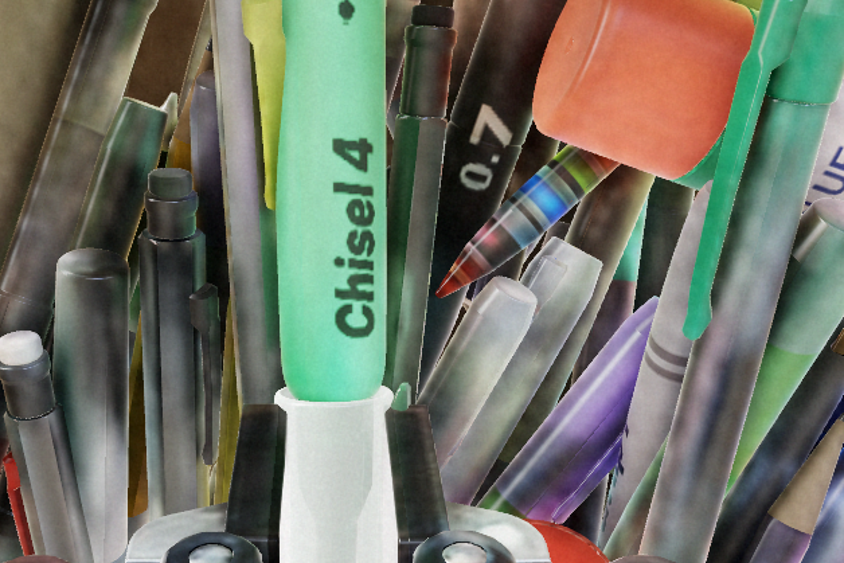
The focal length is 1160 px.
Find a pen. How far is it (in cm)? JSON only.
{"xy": [797, 38], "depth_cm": 13.7}
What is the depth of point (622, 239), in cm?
19.4
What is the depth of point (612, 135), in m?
0.161
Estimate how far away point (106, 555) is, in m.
0.190
